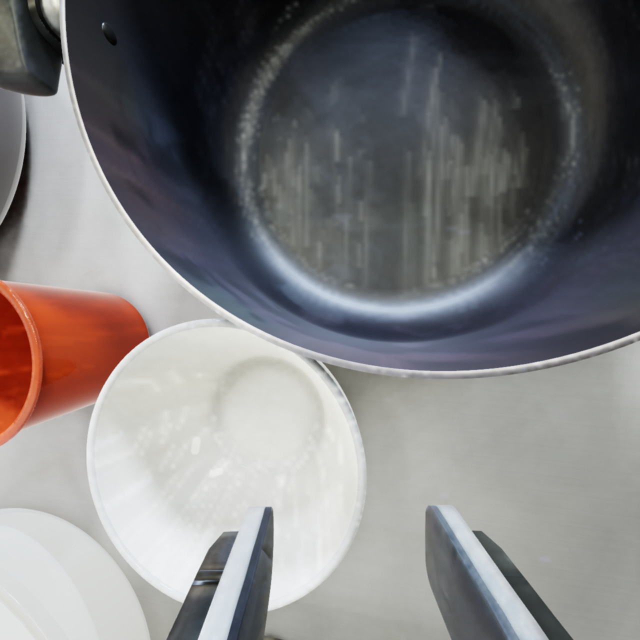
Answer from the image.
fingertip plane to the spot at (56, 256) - 14.5 cm
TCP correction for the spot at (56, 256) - Left: 21.4 cm, up: 10.6 cm
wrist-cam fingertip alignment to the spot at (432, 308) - Right: 6.1 cm, up: 6.5 cm
